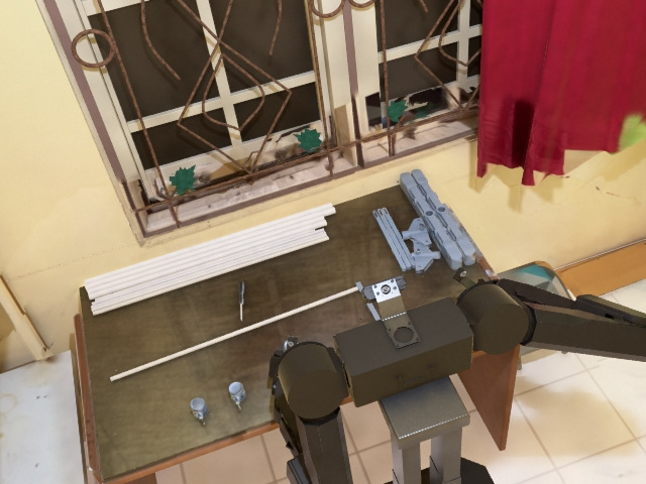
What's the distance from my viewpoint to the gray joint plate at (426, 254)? Approximately 2.28 m.
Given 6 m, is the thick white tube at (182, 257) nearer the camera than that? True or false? True
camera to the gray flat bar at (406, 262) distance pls The depth is 2.28 m.
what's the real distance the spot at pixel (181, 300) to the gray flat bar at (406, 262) My estimate is 0.70 m.
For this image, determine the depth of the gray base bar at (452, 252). Looks like 2.25 m.
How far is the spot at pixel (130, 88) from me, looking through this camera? The depth is 1.99 m.
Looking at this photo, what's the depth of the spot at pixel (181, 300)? Somewhere near 2.29 m.
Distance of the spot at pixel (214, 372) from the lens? It's roughly 2.10 m from the lens.
